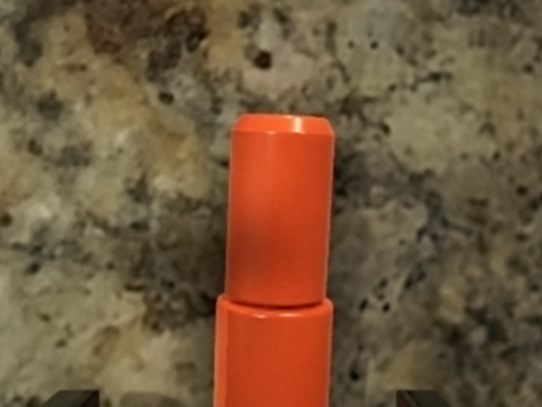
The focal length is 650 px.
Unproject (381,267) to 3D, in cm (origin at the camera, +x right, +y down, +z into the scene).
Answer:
(2.3, 1.3, 13.6)

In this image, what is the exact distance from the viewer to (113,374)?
13.2 centimetres

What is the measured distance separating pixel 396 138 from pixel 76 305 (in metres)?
0.073

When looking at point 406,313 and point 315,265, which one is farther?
point 406,313

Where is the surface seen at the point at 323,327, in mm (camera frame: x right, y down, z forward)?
(10, 22, 117)

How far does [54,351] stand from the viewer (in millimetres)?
130

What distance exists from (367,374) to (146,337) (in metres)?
0.047

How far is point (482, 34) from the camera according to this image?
134 millimetres

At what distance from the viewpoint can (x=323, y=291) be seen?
0.391 ft

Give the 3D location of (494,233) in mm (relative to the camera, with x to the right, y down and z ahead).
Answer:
(47, 6, 138)

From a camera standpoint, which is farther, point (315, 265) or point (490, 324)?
point (490, 324)

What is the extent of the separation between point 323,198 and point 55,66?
5.7cm

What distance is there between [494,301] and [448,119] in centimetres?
4.0

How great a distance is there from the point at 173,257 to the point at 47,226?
25mm

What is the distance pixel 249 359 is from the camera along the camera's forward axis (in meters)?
0.113

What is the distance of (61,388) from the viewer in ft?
0.429

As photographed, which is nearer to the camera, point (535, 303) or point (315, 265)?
point (315, 265)

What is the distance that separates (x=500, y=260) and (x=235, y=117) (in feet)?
0.209

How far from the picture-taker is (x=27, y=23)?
0.407ft

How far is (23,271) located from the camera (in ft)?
0.420

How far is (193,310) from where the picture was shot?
13.2 centimetres
